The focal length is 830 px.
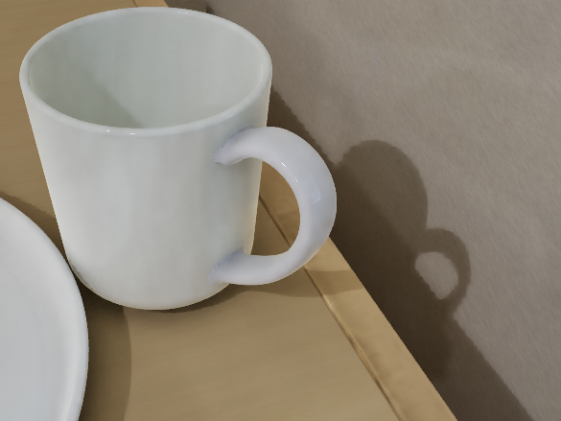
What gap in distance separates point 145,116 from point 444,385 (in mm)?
278

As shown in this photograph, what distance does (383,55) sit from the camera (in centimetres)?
50.4

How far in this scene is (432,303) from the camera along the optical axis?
1.700 ft

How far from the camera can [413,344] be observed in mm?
555

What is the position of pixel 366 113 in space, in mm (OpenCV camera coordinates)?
(57, -63, 542)

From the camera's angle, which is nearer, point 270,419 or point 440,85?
point 270,419

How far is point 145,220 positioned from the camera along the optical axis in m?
0.295

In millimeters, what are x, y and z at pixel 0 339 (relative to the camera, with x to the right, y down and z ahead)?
(-108, 50, 319)

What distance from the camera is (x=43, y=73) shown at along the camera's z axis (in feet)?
1.029

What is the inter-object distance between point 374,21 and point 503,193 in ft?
0.483

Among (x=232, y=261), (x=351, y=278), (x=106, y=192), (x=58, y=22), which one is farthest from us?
(x=58, y=22)

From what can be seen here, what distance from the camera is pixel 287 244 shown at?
37.8cm

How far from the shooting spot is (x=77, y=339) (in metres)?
0.303

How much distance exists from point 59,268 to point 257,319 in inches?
3.24

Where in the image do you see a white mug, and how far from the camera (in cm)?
(172, 195), 28.8 cm

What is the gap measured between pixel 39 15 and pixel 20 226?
234 millimetres

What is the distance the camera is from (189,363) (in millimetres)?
322

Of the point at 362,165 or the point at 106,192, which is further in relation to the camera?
the point at 362,165
